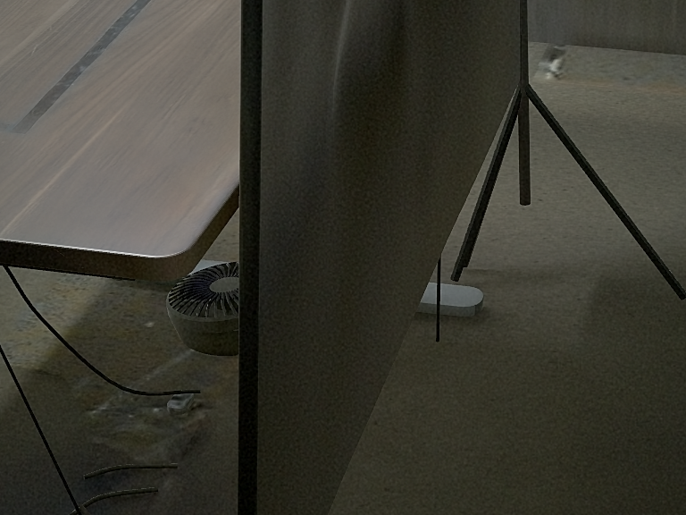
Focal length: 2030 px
How far is the spot at (54, 315) from me, looking through this camera? No need to be exact. Don't use digits.
Answer: three hundred forty-seven centimetres
Which is nearer in depth, the spot at (98, 511) or the spot at (316, 303)?
Answer: the spot at (316, 303)
what's the gap in depth from the spot at (294, 281) to the spot at (455, 316)
No need to be exact. Don't use digits.
Answer: one hundred forty-one centimetres
how far away is the spot at (204, 156) from the camera in this shot
No need to be exact. Don't use digits.
Answer: one hundred ninety-eight centimetres
For this image, is the spot at (74, 443) less than 100 centimetres away from the camera? (yes/no)
Answer: no
